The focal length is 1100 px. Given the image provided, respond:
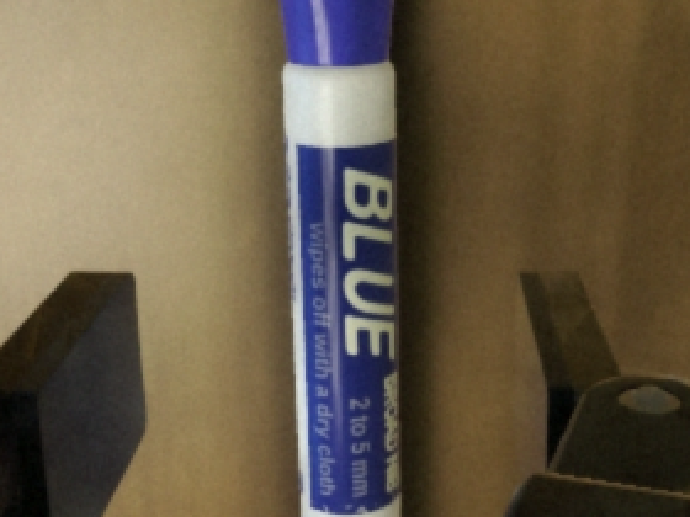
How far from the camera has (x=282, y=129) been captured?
0.184 m

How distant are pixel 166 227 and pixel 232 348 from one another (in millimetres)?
24

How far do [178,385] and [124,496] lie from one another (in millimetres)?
25

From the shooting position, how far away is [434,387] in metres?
0.196

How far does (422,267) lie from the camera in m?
0.189

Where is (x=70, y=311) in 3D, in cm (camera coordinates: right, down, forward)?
(-3.0, 0.6, 12.2)

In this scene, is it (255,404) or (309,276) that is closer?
(309,276)

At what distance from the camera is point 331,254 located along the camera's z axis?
0.563 feet

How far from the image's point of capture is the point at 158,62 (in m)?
0.182

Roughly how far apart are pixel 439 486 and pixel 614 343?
1.63 inches

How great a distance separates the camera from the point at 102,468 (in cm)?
12.2

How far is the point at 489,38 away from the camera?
6.97 inches

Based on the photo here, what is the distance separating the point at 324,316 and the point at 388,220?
1.8 cm

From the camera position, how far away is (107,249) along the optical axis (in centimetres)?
19.2

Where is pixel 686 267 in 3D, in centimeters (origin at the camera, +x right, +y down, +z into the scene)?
(5.9, 0.1, 18.6)
